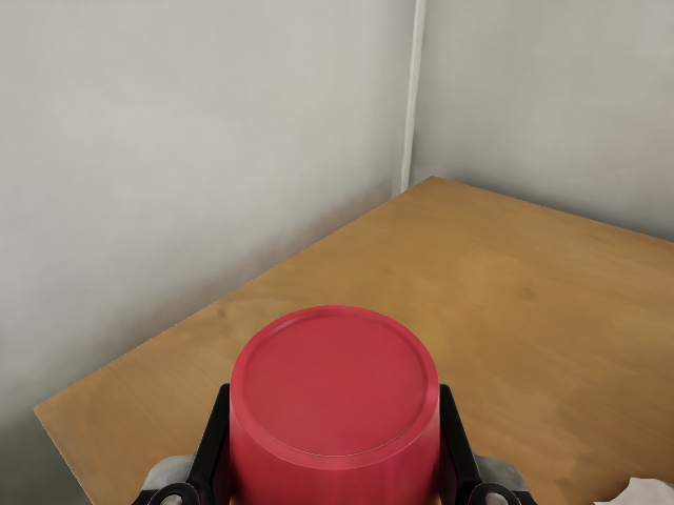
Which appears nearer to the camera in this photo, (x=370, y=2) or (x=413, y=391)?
(x=413, y=391)

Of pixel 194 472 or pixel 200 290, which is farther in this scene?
pixel 200 290

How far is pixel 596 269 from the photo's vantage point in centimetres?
37.1

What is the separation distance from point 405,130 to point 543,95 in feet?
0.607

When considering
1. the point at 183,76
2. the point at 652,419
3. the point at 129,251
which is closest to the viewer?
the point at 652,419

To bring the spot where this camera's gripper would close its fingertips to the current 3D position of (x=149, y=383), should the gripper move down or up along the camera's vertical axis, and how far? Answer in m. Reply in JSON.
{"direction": "down", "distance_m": 0.035}

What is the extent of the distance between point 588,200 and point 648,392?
11.21 inches

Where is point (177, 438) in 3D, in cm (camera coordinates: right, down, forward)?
(-9.1, 10.6, 23.5)

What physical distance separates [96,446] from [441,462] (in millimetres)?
204

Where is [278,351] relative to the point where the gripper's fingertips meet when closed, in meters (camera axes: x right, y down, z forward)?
(-0.017, -0.021, -0.027)

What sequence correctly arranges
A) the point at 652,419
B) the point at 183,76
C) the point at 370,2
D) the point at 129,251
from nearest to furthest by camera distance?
1. the point at 652,419
2. the point at 183,76
3. the point at 129,251
4. the point at 370,2

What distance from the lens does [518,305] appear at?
0.330m

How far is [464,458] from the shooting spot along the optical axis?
0.364 feet

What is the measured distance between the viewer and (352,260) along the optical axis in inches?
15.21

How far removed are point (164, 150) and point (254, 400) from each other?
0.295 m

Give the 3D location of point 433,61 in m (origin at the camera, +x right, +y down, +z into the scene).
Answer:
(0.126, -0.250, 0.540)

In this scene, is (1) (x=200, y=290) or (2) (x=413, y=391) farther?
(1) (x=200, y=290)

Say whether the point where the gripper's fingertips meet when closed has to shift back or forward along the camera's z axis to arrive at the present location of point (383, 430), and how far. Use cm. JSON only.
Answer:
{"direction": "back", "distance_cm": 4.9}

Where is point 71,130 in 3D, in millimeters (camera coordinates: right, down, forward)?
(-187, -85, 290)

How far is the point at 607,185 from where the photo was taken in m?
0.461

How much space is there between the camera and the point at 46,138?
28.1 centimetres

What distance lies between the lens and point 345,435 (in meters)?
0.099

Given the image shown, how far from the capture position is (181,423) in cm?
24.3

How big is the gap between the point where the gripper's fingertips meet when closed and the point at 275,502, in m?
0.052

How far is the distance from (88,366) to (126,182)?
171mm

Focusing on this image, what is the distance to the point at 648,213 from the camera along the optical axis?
44.5 cm

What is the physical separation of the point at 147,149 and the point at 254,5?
15.4 centimetres
